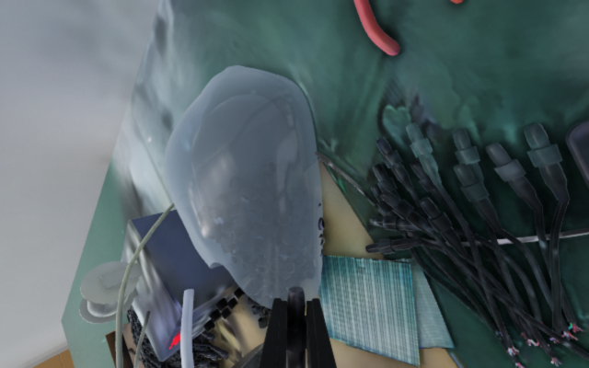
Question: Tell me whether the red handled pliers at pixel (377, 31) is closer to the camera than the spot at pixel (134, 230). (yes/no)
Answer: yes

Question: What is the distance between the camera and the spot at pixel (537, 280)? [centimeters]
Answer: ~16.7 cm

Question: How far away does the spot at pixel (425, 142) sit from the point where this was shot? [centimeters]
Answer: ~18.4 cm

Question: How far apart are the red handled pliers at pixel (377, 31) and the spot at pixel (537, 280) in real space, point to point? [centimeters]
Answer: ~24.2 cm

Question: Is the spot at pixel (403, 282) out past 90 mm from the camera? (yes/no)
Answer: yes

